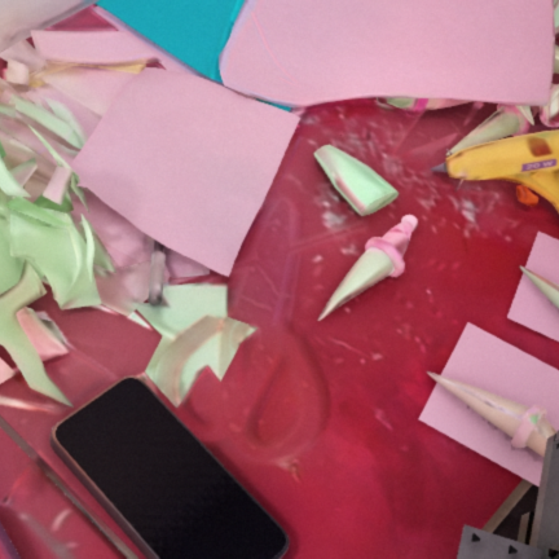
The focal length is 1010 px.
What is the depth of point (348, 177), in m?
0.843
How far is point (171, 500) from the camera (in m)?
0.662
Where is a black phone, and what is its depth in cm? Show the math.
Location: (124, 445)
Endpoints: (124, 533), (210, 451)
Size in the image = sqrt((210 - 124)**2 + (533 - 451)**2) = 119 px
Physical size ~ 8.1 cm
Distance = focal length * physical size / size in the image = 1010 * 8.1 / 119 = 68.7 cm
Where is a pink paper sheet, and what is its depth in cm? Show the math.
Location: (203, 176)
Endpoints: (101, 121), (265, 197)
Size in the image = sqrt((265 - 101)**2 + (197 - 121)**2) = 181 px
Physical size ~ 15.0 cm
Distance = focal length * physical size / size in the image = 1010 * 15.0 / 181 = 83.7 cm
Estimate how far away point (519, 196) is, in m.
0.855
